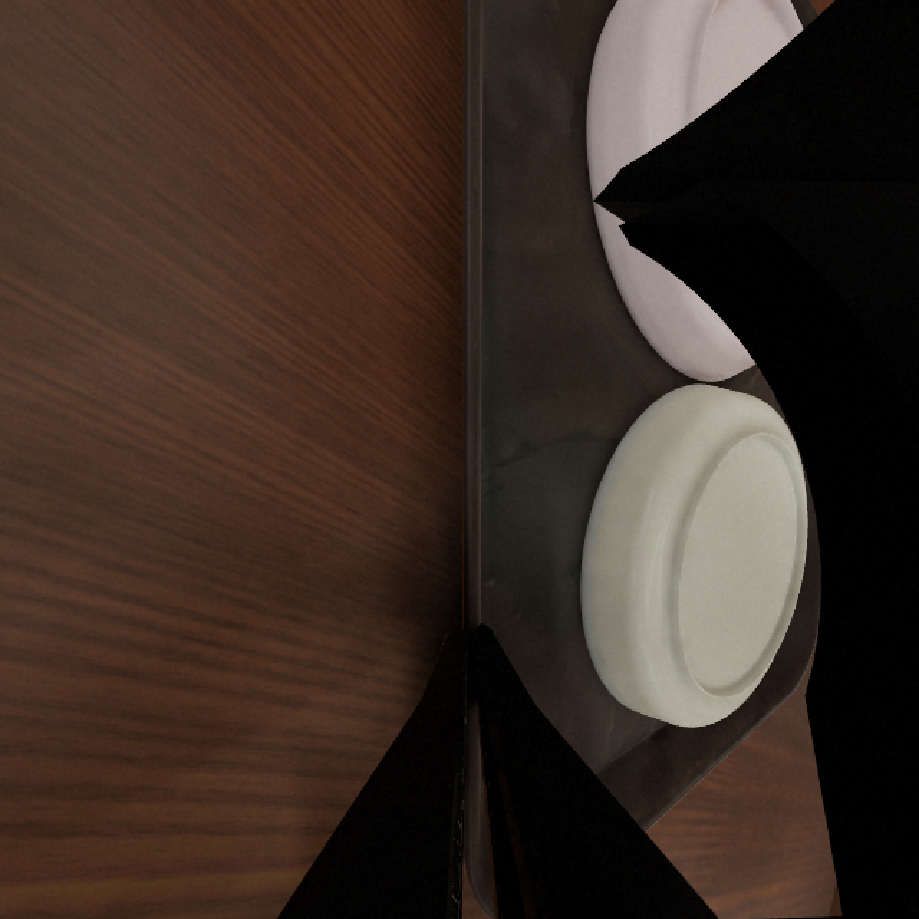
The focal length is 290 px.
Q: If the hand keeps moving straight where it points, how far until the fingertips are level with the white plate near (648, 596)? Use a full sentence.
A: Along where the gripper points, the separation between its tips and the white plate near (648, 596) is 2.0 cm.
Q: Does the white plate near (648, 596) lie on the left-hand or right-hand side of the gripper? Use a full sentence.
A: The lateral correction needed for the white plate near (648, 596) is to the right.
